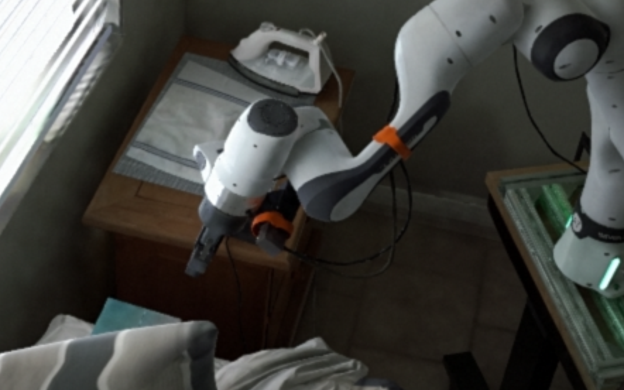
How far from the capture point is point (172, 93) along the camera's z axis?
266.1 cm

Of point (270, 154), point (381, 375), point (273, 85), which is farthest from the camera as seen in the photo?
point (381, 375)

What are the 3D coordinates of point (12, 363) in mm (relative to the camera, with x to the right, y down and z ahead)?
(-398, 224, 1577)

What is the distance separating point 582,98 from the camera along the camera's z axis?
2930 mm

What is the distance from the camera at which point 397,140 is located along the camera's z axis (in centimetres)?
165.1

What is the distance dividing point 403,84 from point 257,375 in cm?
64.5

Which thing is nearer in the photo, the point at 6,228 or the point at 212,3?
the point at 6,228

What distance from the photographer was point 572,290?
2149mm

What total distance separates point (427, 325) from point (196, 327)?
156.6cm

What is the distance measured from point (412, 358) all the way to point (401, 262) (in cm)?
32.9

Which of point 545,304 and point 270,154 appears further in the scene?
point 545,304

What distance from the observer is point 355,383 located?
2125 millimetres

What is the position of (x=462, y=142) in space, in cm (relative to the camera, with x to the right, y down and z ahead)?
(39.4, -13.9, 311.5)

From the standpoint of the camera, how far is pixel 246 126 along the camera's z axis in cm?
162.7

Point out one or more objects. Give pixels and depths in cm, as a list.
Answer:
- white iron [290, 81]: 267.3 cm
- woven mat [180, 182]: 245.7 cm

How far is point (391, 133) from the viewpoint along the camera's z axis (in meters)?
1.656

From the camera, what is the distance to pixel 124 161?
8.166 ft

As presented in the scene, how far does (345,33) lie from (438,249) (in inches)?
26.63
